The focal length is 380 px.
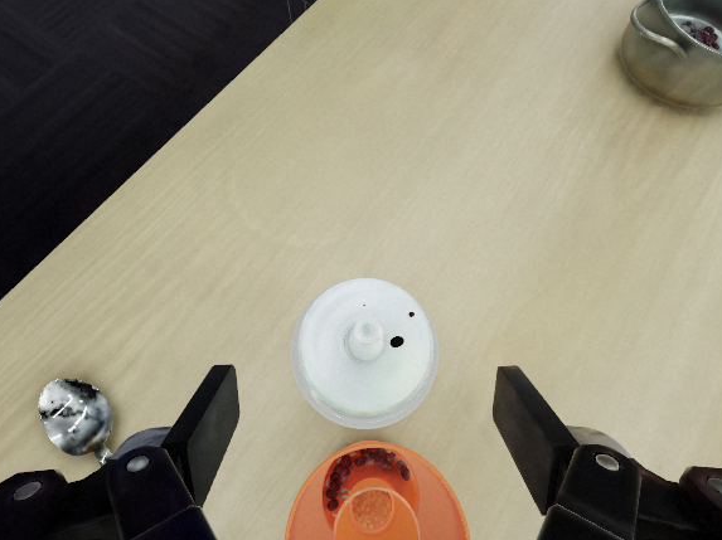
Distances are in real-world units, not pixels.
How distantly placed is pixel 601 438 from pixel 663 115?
34.8 cm

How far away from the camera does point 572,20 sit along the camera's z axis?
1.164ft

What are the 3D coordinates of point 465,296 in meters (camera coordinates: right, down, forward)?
(0.074, 0.019, 0.272)

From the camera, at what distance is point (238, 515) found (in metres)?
0.23

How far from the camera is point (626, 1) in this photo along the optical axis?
363mm

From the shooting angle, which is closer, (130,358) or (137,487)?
(137,487)

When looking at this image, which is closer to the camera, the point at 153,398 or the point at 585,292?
the point at 153,398

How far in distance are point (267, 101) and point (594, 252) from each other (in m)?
0.29

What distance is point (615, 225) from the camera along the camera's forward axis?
290 millimetres

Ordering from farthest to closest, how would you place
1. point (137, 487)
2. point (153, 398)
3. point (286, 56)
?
point (286, 56) > point (153, 398) > point (137, 487)

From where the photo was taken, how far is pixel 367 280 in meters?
0.11

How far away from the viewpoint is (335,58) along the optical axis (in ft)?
1.11

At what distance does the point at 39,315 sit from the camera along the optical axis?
0.26 metres

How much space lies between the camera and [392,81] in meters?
0.33

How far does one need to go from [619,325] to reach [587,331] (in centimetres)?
2.3

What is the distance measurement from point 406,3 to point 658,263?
32.0 cm

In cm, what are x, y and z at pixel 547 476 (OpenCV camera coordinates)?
(4.5, 5.0, 9.3)
